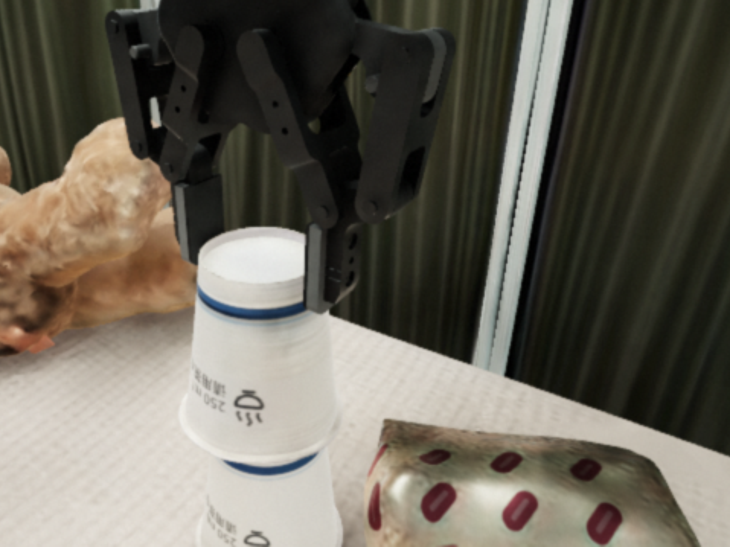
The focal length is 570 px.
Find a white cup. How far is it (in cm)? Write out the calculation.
Location: (288, 396)
Endpoints: (260, 227), (260, 463)
Size in the image = 463 - 227 = 236 px
Physical size ~ 10.4 cm
Distance = focal length * physical size / size in the image = 570 * 10.4 / 236 = 25.1 cm
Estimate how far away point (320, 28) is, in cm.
17.3
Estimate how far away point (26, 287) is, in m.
0.421
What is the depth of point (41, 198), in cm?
40.3
